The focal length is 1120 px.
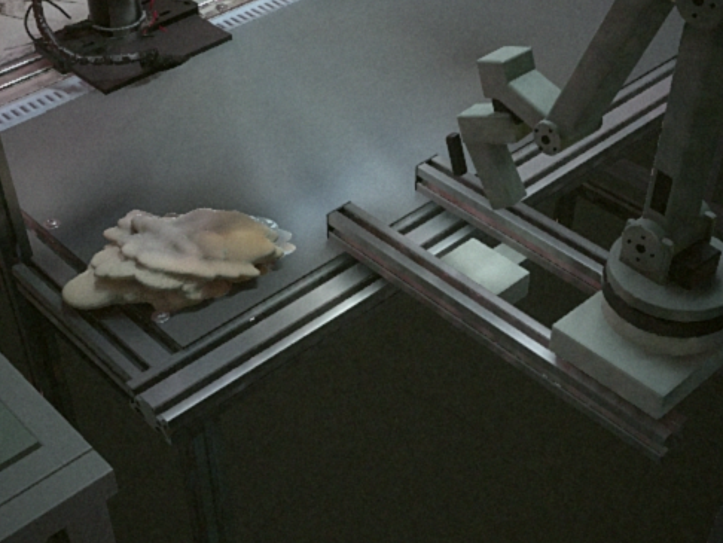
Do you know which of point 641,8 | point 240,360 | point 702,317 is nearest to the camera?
point 641,8

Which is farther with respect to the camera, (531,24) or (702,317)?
(531,24)

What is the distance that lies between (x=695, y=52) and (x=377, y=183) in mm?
441

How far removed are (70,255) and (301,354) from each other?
0.815 feet

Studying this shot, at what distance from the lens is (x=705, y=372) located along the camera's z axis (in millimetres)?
847

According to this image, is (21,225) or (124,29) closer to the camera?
(21,225)

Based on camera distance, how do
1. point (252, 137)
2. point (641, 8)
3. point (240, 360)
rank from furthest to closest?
point (252, 137) > point (240, 360) > point (641, 8)

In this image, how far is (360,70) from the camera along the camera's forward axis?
128.2 cm

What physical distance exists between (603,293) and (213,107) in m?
0.54

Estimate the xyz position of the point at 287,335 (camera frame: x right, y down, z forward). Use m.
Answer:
(-0.064, 0.056, 0.970)

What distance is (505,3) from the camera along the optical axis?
1402 mm

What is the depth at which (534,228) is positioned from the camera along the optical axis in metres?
1.01

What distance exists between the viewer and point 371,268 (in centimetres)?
101.7

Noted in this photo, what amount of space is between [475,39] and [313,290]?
47.7 centimetres

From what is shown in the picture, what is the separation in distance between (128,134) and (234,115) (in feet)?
0.38

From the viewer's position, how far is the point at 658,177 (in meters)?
0.80

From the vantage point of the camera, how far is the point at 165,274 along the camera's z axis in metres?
0.96

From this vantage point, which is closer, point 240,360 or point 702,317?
point 702,317

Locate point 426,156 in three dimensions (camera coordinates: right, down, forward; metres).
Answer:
(0.066, -0.117, 1.151)

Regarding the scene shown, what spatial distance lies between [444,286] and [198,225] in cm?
23.0

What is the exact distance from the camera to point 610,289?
2.772 feet

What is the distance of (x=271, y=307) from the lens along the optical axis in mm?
986

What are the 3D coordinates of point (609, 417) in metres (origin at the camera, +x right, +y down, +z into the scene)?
(0.191, 0.113, 0.870)
